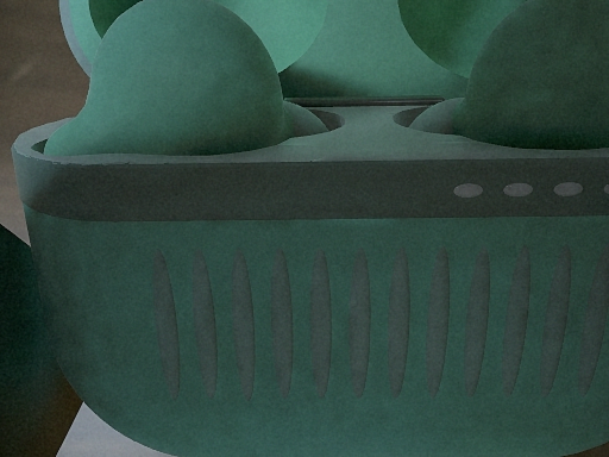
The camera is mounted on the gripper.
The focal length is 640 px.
[INFO] camera-nearest of the spot at (446, 20) and the spot at (277, 239): the spot at (277, 239)
[INFO] closer: the spot at (284, 245) or the spot at (129, 449): the spot at (284, 245)
[INFO] the spot at (162, 112) depth estimate: 4.6 cm
[INFO] measured depth of the spot at (353, 311): 4.9 cm
[INFO] the spot at (498, 133) range from camera: 4.8 cm
[INFO] true distance the spot at (277, 239) to the spot at (446, 20): 4.0 cm
